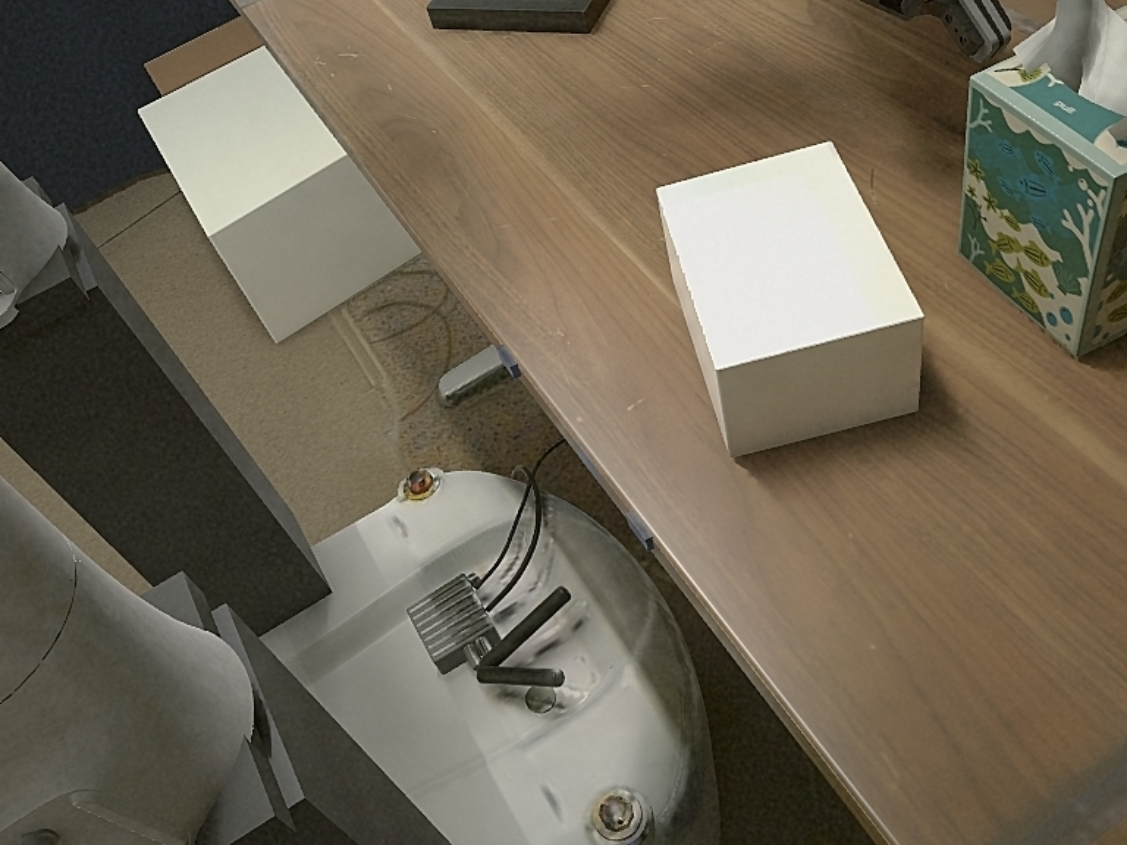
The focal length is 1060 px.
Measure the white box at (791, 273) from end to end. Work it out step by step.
True span ≈ 17.4 cm
Opposite edges: (761, 160), (834, 431)
Span in pixels = √((834 - 761)² + (431 - 160)²) = 281 px
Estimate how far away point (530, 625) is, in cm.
112.8
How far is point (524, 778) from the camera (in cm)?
105.1
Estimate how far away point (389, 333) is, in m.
2.044
